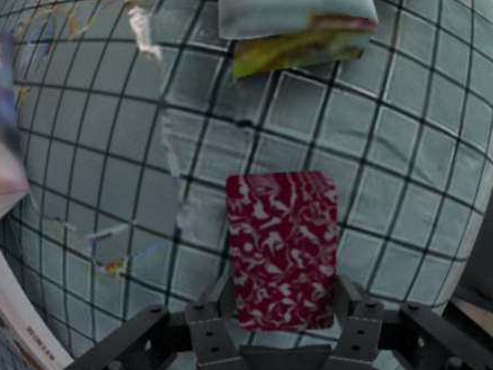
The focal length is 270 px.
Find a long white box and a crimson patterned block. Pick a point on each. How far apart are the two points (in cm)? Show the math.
Long white box: pixel (3, 288), depth: about 14.9 cm
Crimson patterned block: pixel (295, 269), depth: about 14.6 cm
Offset in the image plane: about 27.0 cm
Depth offset = 14.9 - 14.6 = 0.3 cm
Total distance = sqrt(offset in the image plane^2 + depth offset^2) = sqrt(27.0^2 + 0.3^2) = 27.0 cm
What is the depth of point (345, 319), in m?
0.118
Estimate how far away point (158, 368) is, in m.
0.088
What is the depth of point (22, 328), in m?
0.157
